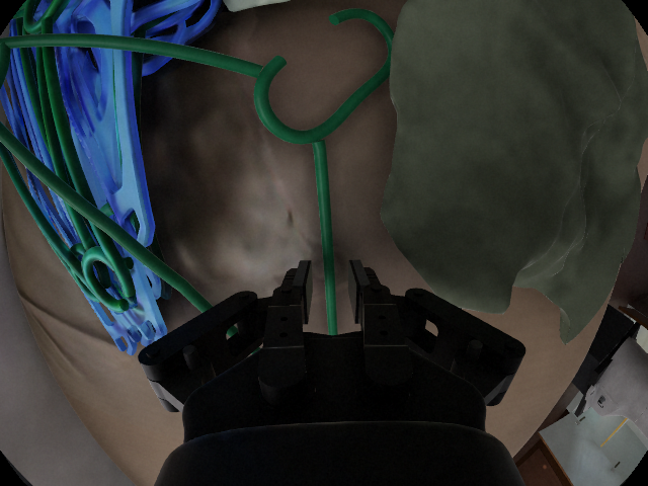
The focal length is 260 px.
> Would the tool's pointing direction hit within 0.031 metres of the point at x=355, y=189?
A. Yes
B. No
B
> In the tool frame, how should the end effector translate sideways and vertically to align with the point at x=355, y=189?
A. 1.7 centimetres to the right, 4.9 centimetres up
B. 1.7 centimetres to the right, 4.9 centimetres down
A
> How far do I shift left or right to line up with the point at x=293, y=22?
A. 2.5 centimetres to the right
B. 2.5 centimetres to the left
B
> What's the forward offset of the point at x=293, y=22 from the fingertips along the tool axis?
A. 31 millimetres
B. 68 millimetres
A
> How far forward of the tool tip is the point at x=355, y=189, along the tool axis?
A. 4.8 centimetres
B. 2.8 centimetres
B
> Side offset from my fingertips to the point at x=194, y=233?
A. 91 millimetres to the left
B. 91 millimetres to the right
A
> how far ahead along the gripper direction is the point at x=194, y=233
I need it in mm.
17 millimetres.
